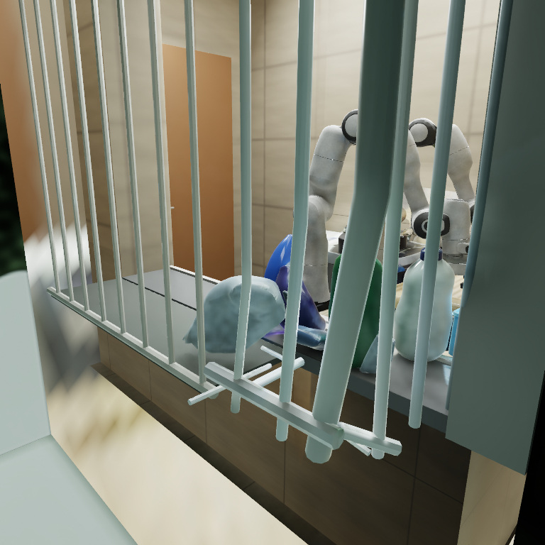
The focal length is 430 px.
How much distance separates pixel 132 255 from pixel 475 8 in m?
2.107

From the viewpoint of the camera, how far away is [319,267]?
1.583 metres

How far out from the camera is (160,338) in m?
1.265

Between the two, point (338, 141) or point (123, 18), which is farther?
point (338, 141)

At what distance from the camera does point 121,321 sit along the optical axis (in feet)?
4.068

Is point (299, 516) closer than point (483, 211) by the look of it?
No

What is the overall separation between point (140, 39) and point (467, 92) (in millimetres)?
1667

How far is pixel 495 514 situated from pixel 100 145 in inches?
96.10

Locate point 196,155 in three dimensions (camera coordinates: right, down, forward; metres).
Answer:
(-0.151, -0.232, 0.853)

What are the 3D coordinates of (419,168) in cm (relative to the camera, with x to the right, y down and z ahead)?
(47.9, -34.0, 141.1)

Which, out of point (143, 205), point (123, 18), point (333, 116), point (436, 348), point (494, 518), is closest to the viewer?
point (123, 18)

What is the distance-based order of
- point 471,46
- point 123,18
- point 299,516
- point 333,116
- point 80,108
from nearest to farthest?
1. point 123,18
2. point 80,108
3. point 299,516
4. point 471,46
5. point 333,116

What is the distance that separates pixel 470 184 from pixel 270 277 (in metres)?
1.003

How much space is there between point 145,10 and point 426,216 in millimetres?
1371

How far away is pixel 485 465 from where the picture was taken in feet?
3.838

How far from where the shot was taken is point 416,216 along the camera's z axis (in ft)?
4.652

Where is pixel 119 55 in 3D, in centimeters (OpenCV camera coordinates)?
(-60.0, -85.1, 169.4)

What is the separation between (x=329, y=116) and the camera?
2949 millimetres

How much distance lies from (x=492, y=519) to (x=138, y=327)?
1.270 metres

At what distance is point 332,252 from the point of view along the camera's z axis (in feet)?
7.587

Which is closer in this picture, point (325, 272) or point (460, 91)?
point (325, 272)

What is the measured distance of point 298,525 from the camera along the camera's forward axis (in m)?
1.672

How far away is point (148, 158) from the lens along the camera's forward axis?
1.862 meters
